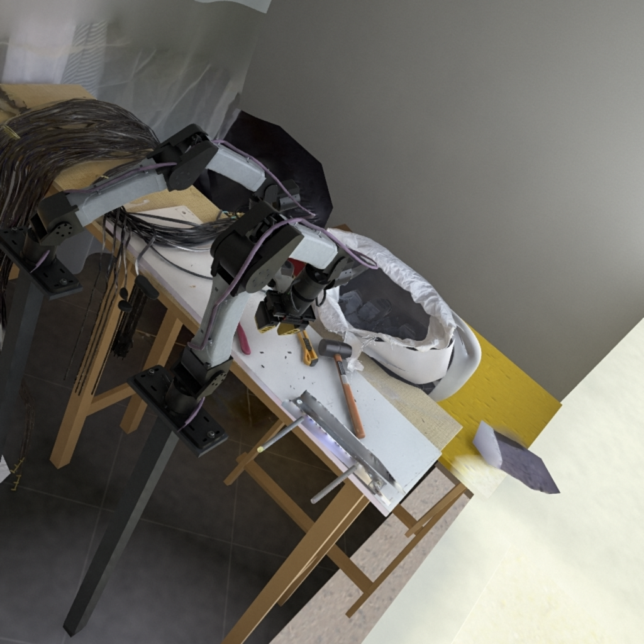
**Question:** Which object has the greater depth, the large black cable bundles at pixel [97, 139] or the surface at [255, 358]?
**Answer:** the large black cable bundles at pixel [97, 139]

**Question:** Along the camera's optical axis, how much farther is the black rubber mallet at pixel [342, 348] than the surface at [164, 426] (feet)?
**Answer:** 1.0 ft

**Question:** Depth of the surface at [229, 201] from the viewer (feet)?
**Answer:** 8.8 ft

